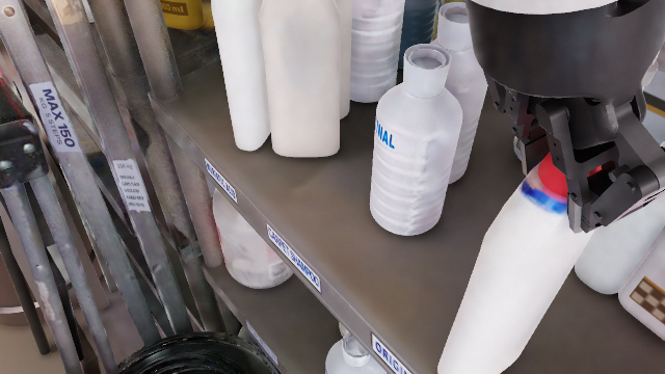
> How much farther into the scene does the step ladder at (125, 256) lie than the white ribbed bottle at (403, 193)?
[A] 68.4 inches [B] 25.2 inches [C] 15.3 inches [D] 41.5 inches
[C] 15.3 inches
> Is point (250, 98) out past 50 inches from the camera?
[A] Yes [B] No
[B] No
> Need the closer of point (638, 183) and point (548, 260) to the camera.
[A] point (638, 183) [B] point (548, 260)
[A] point (638, 183)
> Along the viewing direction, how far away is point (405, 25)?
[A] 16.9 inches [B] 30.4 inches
[B] 30.4 inches
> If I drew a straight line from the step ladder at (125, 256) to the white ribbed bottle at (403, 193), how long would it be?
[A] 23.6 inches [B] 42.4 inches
[A] 23.6 inches
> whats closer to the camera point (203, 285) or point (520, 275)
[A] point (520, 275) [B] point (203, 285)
[A] point (520, 275)
